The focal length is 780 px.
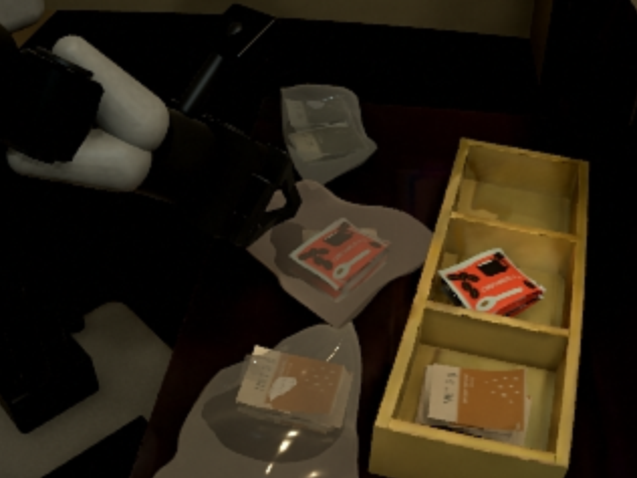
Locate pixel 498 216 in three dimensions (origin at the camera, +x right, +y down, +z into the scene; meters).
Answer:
(0.160, -0.019, 0.677)

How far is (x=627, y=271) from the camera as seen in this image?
64.5 centimetres

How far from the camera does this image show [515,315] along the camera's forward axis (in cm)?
58.2

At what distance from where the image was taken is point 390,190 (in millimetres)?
730

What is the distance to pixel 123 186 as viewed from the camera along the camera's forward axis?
0.44 m

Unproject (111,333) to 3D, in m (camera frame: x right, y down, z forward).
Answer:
(-0.372, 0.173, 1.361)

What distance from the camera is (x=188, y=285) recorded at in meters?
1.75

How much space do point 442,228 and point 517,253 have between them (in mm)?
69

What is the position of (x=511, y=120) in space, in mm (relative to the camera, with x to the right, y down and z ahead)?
(213, -130, 832)

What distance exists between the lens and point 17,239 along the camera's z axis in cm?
100.8

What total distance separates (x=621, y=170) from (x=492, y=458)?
42.8 centimetres

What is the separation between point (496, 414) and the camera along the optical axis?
1.620 ft

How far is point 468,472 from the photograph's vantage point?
0.46 meters

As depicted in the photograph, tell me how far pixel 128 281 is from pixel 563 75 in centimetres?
130.3

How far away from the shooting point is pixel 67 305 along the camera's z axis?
1693 millimetres
